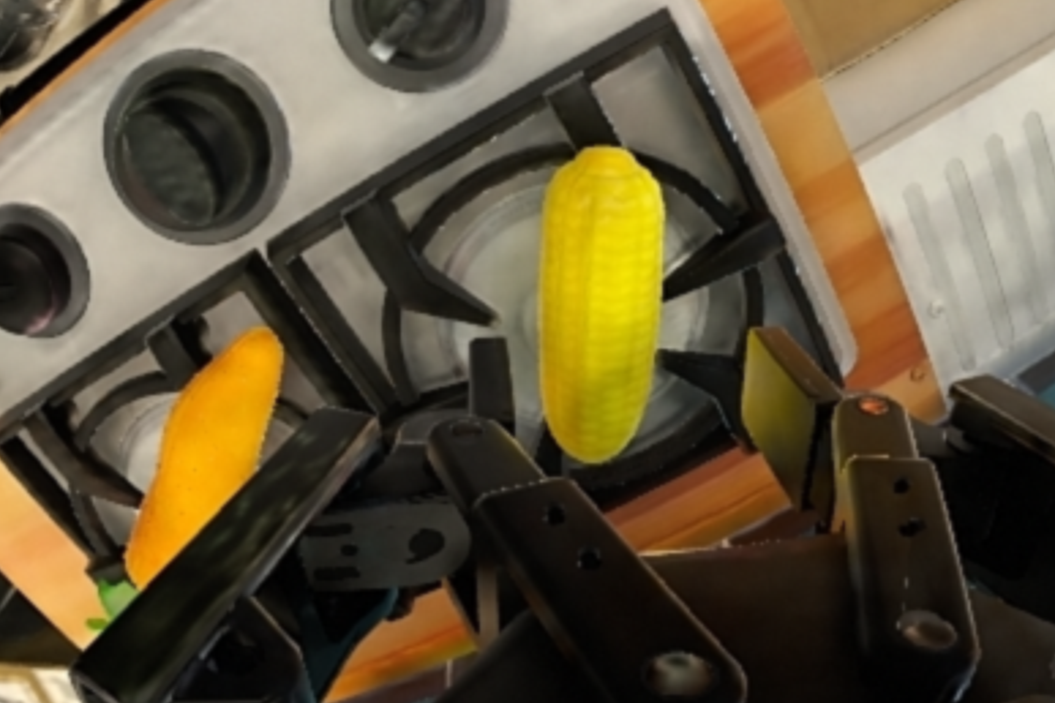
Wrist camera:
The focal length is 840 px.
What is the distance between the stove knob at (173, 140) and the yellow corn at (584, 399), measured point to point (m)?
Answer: about 0.130 meters
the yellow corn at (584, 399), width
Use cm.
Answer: about 3.1 centimeters
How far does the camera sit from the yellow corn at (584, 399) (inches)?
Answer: about 8.5 inches
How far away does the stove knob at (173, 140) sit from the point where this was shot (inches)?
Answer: about 8.3 inches
